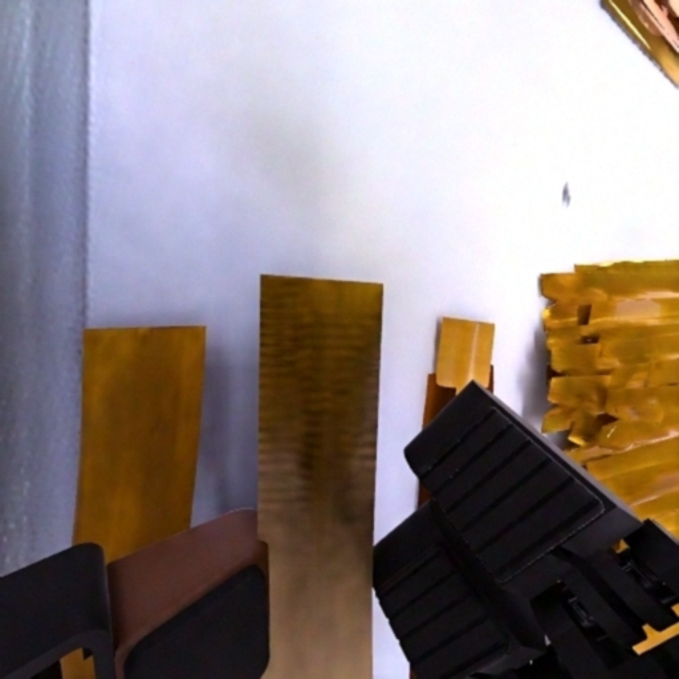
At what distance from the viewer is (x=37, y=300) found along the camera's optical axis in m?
0.074

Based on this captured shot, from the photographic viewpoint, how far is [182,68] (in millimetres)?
82

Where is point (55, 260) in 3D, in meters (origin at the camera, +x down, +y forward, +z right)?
(-0.022, 0.075, -0.080)

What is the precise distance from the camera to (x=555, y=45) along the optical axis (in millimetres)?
120

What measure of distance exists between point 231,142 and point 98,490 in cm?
11.2

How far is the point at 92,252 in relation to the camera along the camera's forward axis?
77mm

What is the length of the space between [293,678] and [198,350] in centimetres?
8.1

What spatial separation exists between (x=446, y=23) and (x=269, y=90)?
0.079 meters

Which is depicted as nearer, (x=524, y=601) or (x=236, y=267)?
(x=524, y=601)

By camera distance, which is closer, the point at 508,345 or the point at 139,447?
the point at 139,447

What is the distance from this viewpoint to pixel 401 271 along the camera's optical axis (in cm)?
10.3

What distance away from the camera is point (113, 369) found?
2.99 inches

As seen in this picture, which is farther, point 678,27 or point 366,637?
point 678,27

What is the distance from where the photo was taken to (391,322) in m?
0.102

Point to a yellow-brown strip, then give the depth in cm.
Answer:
(459, 341), 10.6 cm

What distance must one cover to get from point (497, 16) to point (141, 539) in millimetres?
230

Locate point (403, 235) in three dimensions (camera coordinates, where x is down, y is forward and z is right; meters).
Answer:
(-0.040, 0.103, 0.025)

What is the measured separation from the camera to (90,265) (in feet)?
0.254
